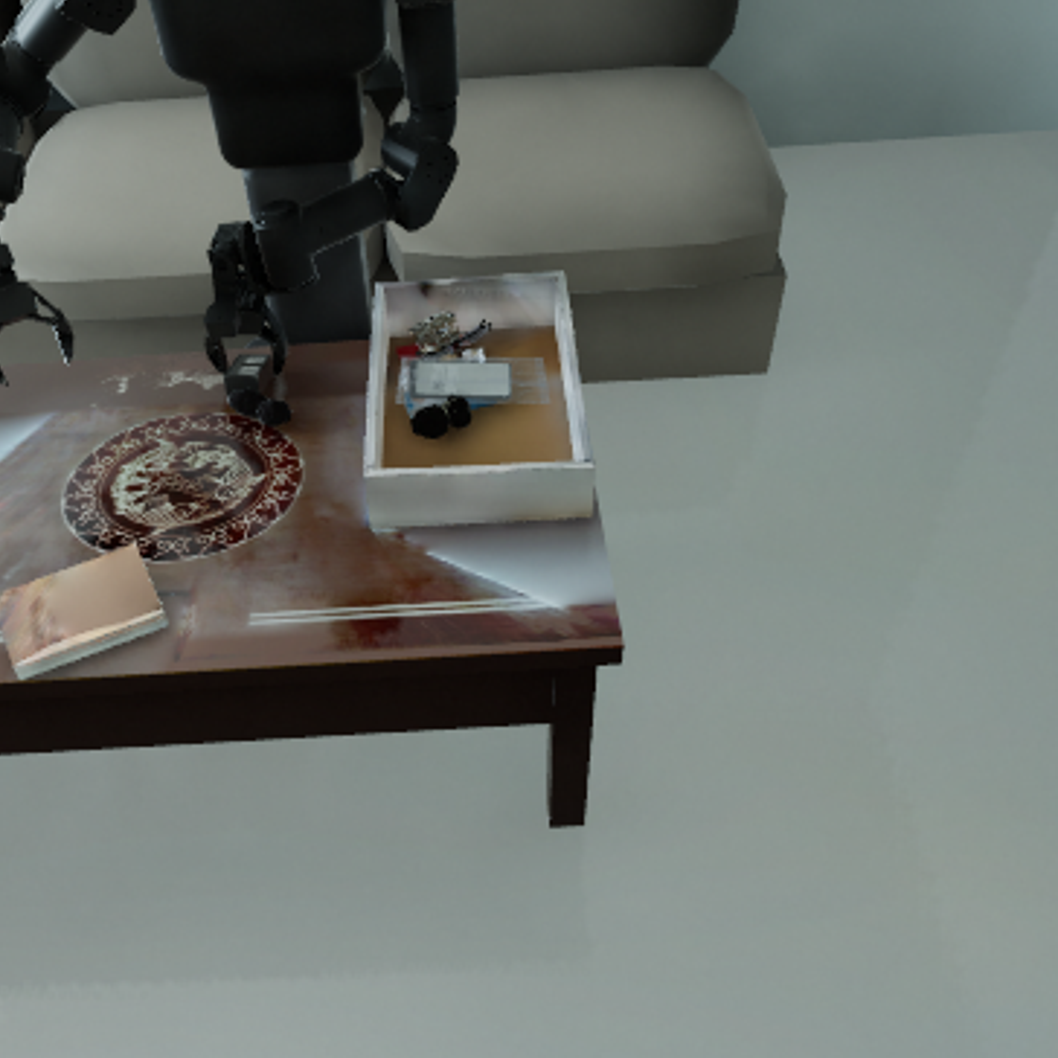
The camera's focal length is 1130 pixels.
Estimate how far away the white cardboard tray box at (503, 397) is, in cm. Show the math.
True span ≈ 32.8 cm
Edges: (366, 406), (580, 393)
Span in pixels = sqrt((580 - 366)^2 + (406 - 393)^2) = 214 px
Depth = focal length * true span / span in pixels = 1130 * 32.8 / 214 = 173.2 cm
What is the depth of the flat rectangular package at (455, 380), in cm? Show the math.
True span ≈ 24.2 cm
Edges: (398, 380), (545, 380)
Span in pixels = 545 - 398 = 147 px
Depth = focal length * true span / span in pixels = 1130 * 24.2 / 147 = 186.0 cm
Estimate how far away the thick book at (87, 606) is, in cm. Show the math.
True span ≈ 21.2 cm
Edges: (3, 638), (150, 584)
Span in pixels = sqrt((150 - 3)^2 + (638 - 584)^2) = 157 px
Depth = focal length * true span / span in pixels = 1130 * 21.2 / 157 = 152.6 cm
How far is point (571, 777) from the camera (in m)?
1.812
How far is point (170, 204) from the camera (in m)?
2.553
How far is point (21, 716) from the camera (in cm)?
167.1
